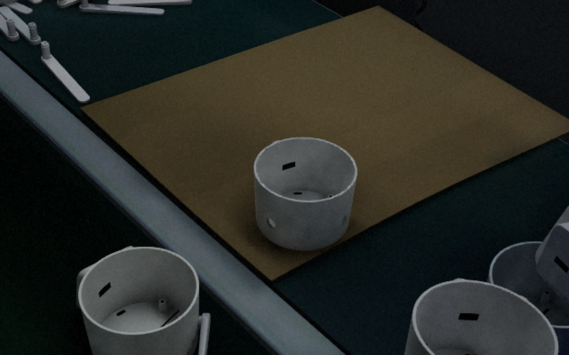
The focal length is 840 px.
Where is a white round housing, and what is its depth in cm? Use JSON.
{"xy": [308, 169], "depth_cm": 76.8}
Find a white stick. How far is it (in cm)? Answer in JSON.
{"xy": [76, 93], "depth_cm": 90.0}
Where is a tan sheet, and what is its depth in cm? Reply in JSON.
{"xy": [402, 135], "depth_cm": 85.8}
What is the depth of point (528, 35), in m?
2.47
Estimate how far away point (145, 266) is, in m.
0.66
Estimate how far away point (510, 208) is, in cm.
78.2
